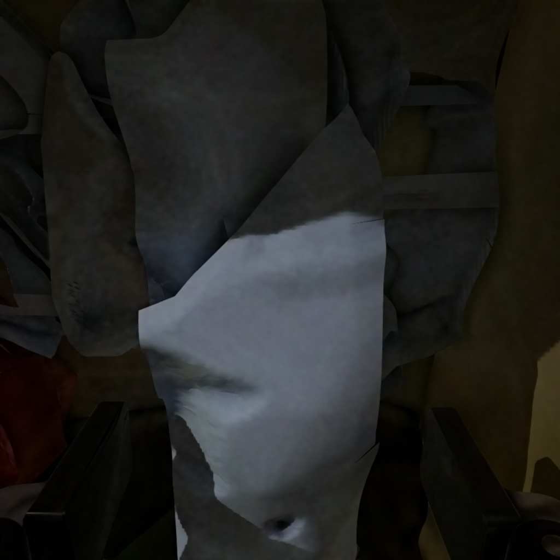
Which is nearer to the camera, would you say: the spot at 497,250 or the spot at 110,78? Return JSON. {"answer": "spot at 110,78"}
Distance of the spot at 129,535 from the lens, in centimeters? Return JSON. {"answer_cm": 24.9}
Quick one: depth of the spot at 303,483, in centimeters? Return JSON. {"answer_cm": 10.4}
Is it the spot at 291,50 or the spot at 485,221 that's farther from the camera? Return JSON. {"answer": "spot at 485,221"}
Can you estimate how far the spot at 485,221 is from the spot at 129,535, in centimeters? Return JSON. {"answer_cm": 23.6}
